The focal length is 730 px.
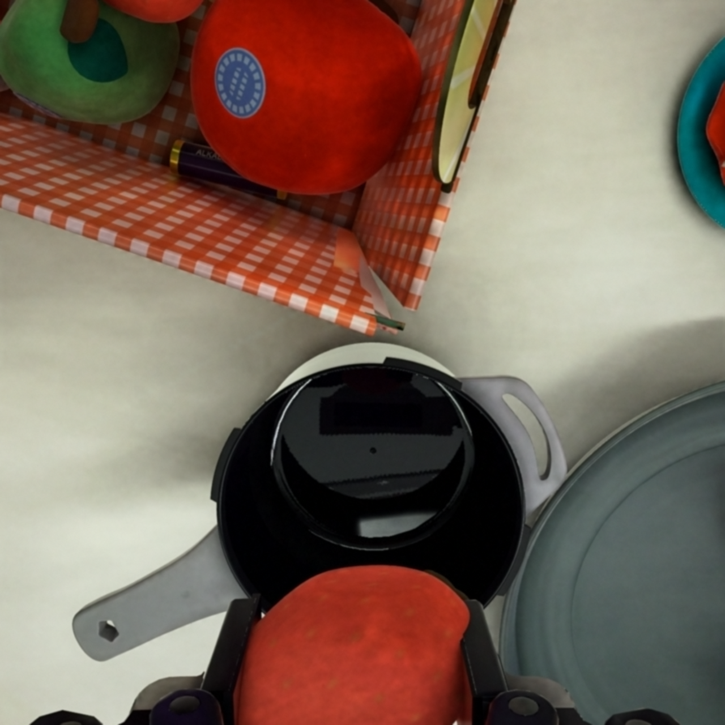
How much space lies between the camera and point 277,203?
0.321 meters

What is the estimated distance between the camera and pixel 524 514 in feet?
0.874

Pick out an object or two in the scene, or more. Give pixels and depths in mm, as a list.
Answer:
- small black pot [429,463]: 346 mm
- red plush toy [291,92]: 238 mm

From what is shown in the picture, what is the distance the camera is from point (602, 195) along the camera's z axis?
1.065ft

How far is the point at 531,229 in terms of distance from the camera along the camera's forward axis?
0.328m

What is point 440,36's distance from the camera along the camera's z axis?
0.882 feet

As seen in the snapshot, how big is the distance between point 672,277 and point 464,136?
6.09 inches

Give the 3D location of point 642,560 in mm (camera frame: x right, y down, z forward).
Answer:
(132, 93, 345)

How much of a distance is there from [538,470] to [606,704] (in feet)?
0.401

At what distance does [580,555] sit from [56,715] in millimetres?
271

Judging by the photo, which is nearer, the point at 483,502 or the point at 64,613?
the point at 483,502

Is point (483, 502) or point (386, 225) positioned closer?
point (386, 225)

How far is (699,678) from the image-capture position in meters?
0.356

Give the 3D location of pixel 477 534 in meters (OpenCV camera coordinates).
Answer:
(0.050, 0.075, 0.319)

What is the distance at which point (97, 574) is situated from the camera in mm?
362

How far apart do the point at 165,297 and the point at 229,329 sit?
0.033 metres

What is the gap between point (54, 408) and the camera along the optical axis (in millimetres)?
347

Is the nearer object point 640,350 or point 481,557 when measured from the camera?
point 481,557
